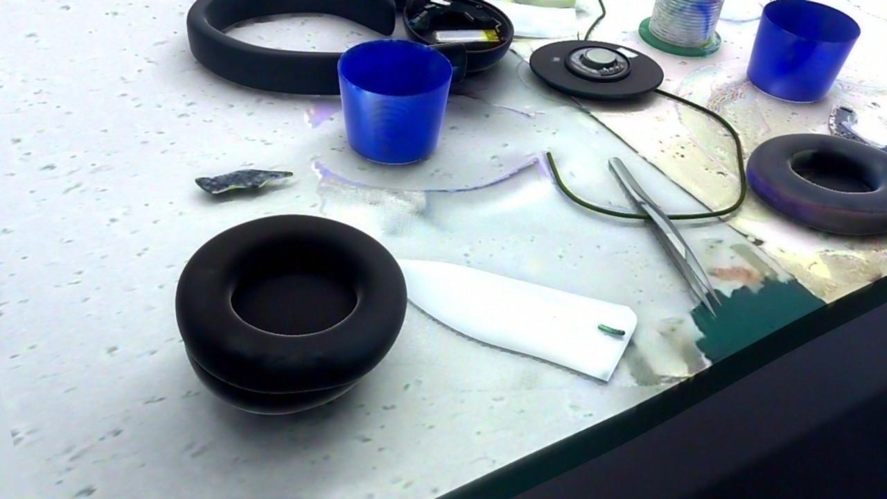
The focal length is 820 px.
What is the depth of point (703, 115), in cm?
55.5
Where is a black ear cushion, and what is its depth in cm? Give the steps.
Position in the image: (339, 305)
Opposite edges: (184, 345), (403, 274)
Size in pixels = sqrt((403 - 184)^2 + (345 - 274)^2) = 230 px
True size: about 9.4 cm
Depth = focal length * true size / size in pixels = 820 * 9.4 / 230 = 33.5 cm
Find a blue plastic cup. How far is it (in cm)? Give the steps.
Position in the image: (408, 73)
Opposite edges: (394, 39), (394, 164)
Size in pixels = 164 - 39 = 125 px
True size: about 7.8 cm
Depth = focal length * true size / size in pixels = 820 * 7.8 / 125 = 51.2 cm
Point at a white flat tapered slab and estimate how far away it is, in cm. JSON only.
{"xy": [524, 312], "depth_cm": 39.3}
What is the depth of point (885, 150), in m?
0.53
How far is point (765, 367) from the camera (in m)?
1.39
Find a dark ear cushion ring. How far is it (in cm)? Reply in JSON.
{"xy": [765, 169], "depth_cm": 47.9}
